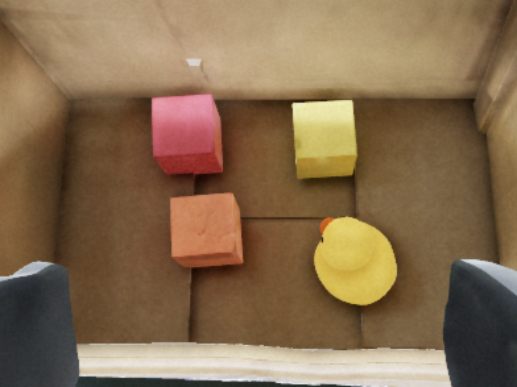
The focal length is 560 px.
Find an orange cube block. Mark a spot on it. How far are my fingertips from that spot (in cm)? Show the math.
Where the fingertips would meet: at (262, 313), depth ≈ 9.3 cm
Orange cube block: at (199, 234), depth ≈ 30.5 cm
Forward = object depth − fingertip depth = 30.5 − 9.3 = 21.2 cm
Right of the fingertips ≈ -4.9 cm
Down from the fingertips ≈ -1.5 cm
Total distance = √(forward² + right² + down²) = √(21.2² + (-4.9)² + (-1.5)²) = 21.8 cm
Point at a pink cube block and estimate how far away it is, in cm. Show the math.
Position in the image: (180, 133)
Opposite edges: (184, 96), (188, 172)
Size in the image = √((188 − 184)² + (172 − 96)²) = 76 px
Physical size ≈ 4.5 cm
Distance = focal length × physical size ÷ size in the image = 560 × 4.5 ÷ 76 = 33.2 cm
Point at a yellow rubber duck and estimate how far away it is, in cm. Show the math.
Position in the image: (355, 273)
Opposite edges: (315, 254), (396, 268)
Size in the image = √((396 − 315)² + (268 − 254)²) = 82 px
Physical size ≈ 4.7 cm
Distance = focal length × physical size ÷ size in the image = 560 × 4.7 ÷ 82 = 32.1 cm
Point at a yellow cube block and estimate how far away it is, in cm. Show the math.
Position in the image: (334, 130)
Opposite edges: (322, 101), (327, 176)
Size in the image = √((327 − 322)² + (176 − 101)²) = 75 px
Physical size ≈ 4.5 cm
Distance = focal length × physical size ÷ size in the image = 560 × 4.5 ÷ 75 = 33.6 cm
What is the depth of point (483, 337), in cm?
7.4
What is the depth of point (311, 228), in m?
0.344
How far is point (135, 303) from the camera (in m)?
0.329
